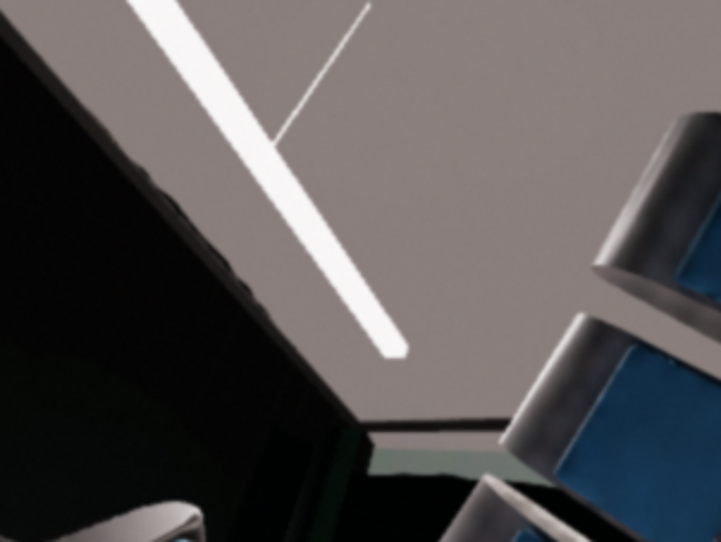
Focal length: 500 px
Can you tell me which is farther away, point (669, 170) or point (356, 428)? Tell me briefly. The more distant is point (356, 428).
Tell me how far into the scene point (600, 356) sits, measured from the camera. Measure in mm. Tell me briefly. Point (600, 356) sits about 77 millimeters away.
Kindly provide the distance between point (693, 395) and point (356, 428). Measure in mm. Tell me briefly. 2003 millimeters or so.
How far away from the viewer does point (717, 213) sit? Measure in mm. Tell me briefly. Roughly 67 millimeters from the viewpoint.
I want to know how far point (693, 395) is from the camera. Measure in mm. Tell me briefly. About 71 millimeters from the camera.
